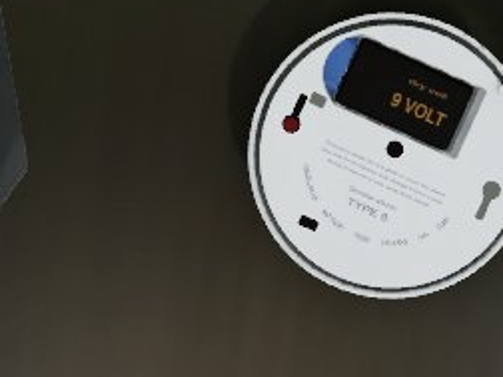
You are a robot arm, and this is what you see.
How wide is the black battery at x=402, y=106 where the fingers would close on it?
2.5 cm.
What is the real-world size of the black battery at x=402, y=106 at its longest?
4.4 cm.
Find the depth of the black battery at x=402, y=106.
27.5 cm.
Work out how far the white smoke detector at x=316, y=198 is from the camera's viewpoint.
27.4 cm.
